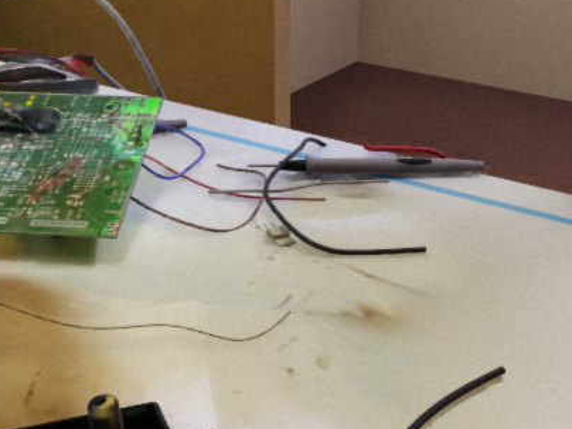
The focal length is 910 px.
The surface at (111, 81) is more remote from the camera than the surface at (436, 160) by 19 centimeters.
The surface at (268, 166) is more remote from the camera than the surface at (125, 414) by 24 centimeters.
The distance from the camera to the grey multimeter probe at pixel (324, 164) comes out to 60 centimeters.
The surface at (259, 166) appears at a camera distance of 60 centimeters.
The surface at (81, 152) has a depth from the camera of 55 centimeters.
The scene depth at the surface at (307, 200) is 57 centimeters.
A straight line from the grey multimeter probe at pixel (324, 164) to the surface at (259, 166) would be 4 centimeters long.
